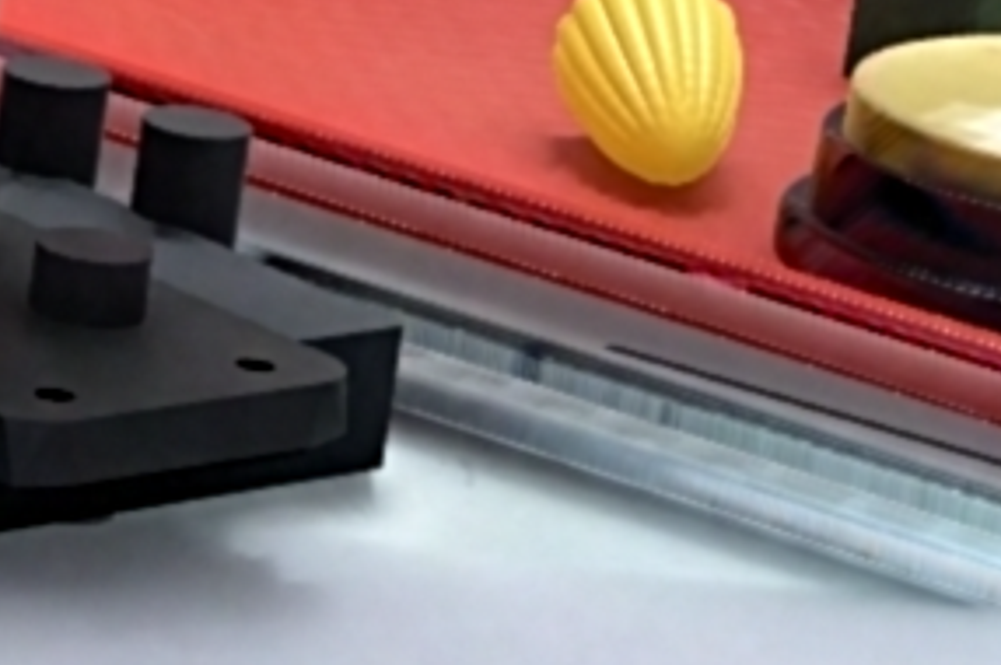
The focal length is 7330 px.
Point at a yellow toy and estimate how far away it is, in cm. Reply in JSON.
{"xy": [673, 71], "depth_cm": 125.1}
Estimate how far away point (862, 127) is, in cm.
120.9
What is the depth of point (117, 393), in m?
1.061
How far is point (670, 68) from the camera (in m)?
1.251
